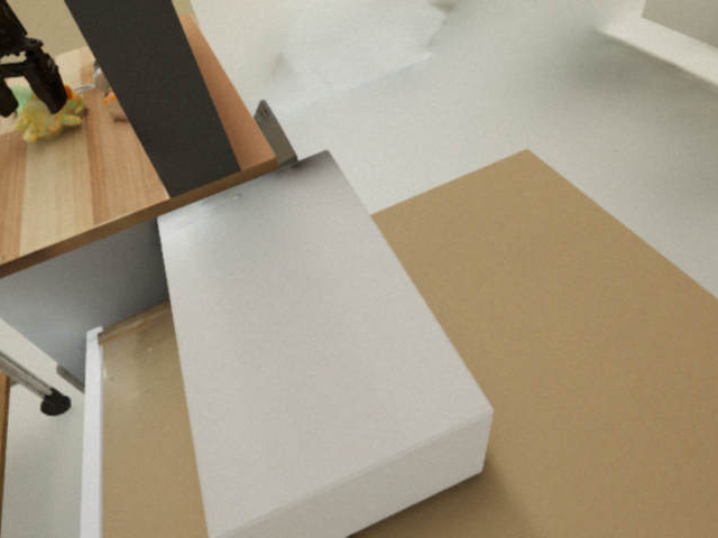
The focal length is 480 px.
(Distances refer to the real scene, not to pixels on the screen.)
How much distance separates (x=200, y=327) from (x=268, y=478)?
0.380 ft

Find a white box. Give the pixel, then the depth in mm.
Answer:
(338,383), 280 mm

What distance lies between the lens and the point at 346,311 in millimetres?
312

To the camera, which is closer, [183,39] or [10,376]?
[183,39]

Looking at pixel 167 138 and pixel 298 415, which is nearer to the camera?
pixel 298 415

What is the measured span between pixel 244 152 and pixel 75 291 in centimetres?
19.9

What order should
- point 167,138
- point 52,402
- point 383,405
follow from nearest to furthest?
point 383,405 < point 167,138 < point 52,402

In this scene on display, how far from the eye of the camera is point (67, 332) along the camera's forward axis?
45.4cm

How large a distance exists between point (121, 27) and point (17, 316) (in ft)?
0.910

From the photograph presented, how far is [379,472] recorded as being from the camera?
25.5 cm

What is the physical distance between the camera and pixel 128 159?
0.436 meters

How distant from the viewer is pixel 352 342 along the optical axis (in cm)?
29.6

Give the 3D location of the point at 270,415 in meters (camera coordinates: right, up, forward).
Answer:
(-0.051, -0.084, 0.273)

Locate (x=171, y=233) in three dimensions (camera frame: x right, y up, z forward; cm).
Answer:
(-15.4, 2.9, 38.6)

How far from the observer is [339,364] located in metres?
0.288

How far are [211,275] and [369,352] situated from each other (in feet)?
0.453

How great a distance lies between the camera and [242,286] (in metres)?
0.338

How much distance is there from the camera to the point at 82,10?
284 mm
